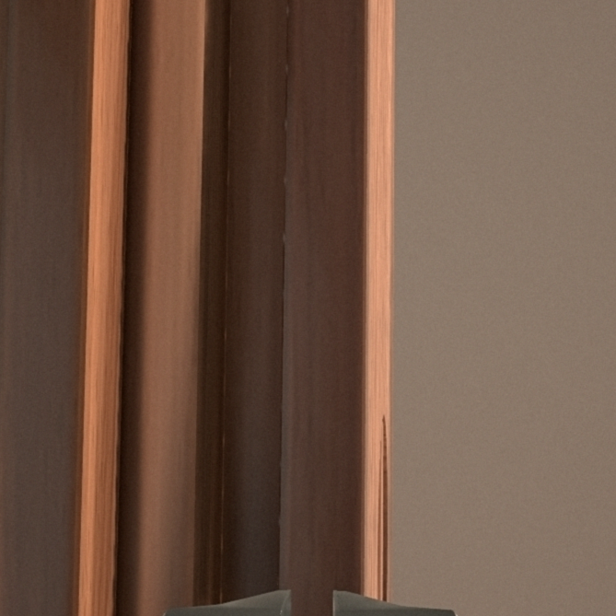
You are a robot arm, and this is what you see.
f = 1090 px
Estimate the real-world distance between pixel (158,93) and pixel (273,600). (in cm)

10.4

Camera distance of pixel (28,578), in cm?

17.4

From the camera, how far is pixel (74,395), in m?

0.175

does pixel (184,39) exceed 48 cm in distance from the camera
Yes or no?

No

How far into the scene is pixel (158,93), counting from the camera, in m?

0.198

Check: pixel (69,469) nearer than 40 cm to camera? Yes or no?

Yes

